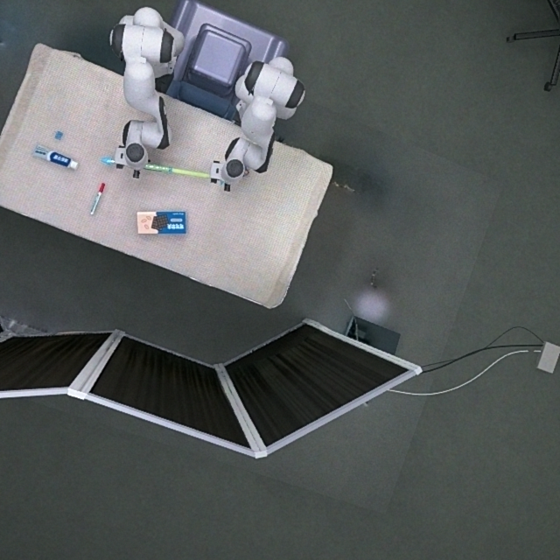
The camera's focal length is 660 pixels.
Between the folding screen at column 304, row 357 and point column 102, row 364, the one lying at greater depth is the folding screen at column 304, row 357.
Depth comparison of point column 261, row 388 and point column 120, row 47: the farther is point column 261, row 388.
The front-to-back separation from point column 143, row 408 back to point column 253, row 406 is 2 ft.
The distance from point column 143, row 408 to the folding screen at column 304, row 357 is 3 ft.
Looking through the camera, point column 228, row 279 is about 10 ft away.
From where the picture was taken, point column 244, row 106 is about 9 ft away.
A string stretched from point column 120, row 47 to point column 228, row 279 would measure 4 ft.
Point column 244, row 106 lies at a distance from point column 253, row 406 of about 4 ft.
